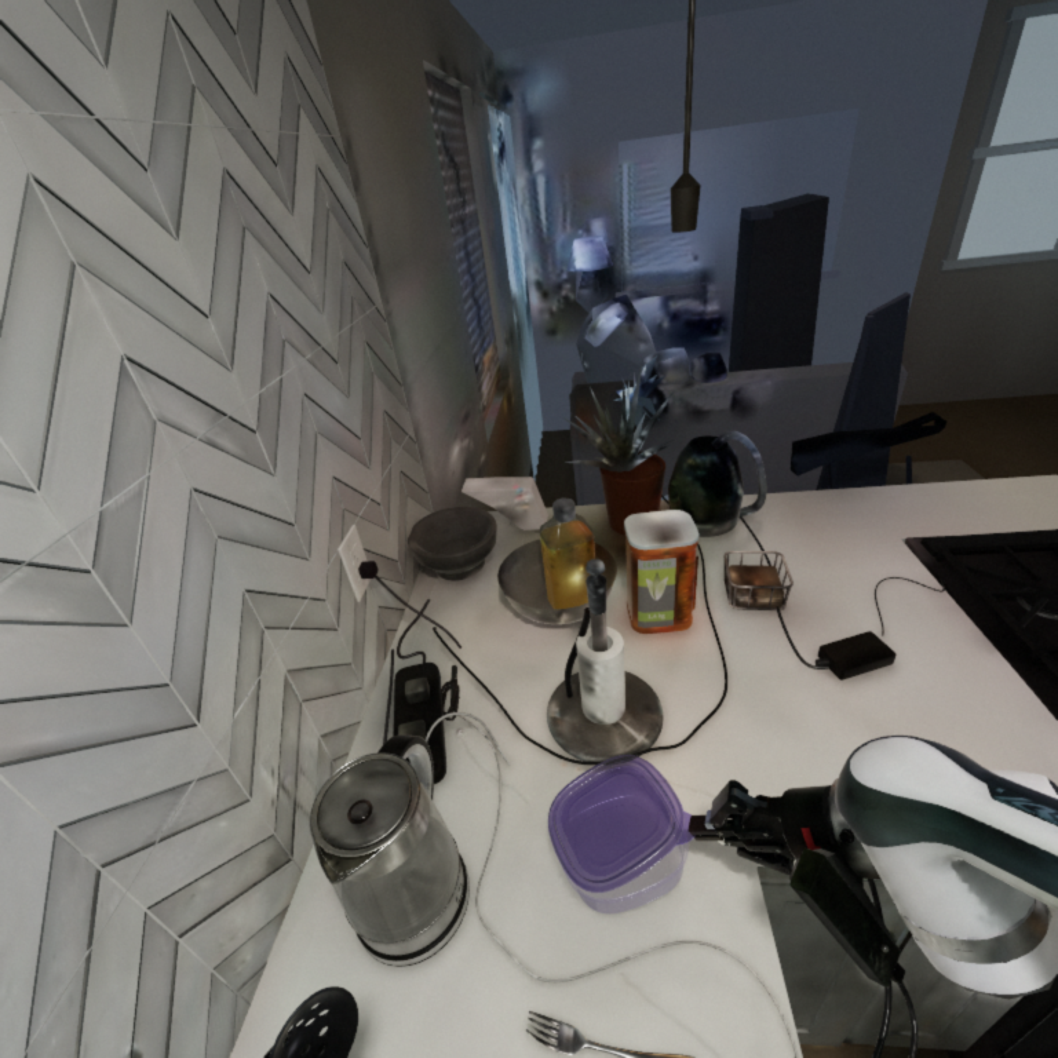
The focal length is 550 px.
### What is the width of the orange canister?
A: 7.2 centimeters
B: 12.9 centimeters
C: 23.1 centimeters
B

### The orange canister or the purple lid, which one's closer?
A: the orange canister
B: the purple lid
B

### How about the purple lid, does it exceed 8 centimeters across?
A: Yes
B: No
A

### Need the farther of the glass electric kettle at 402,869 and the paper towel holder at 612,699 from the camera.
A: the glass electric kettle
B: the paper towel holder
B

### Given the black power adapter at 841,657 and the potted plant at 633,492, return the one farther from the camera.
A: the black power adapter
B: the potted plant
B

